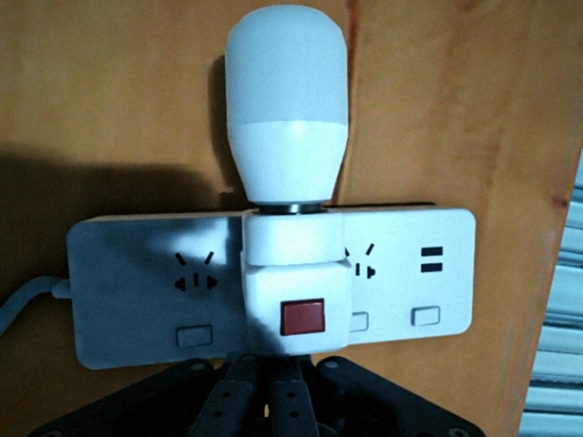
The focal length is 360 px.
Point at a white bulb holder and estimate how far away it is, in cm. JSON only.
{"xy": [304, 309], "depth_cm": 12.9}
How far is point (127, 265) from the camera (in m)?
0.17
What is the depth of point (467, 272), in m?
0.20
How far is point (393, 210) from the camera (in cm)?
19.4
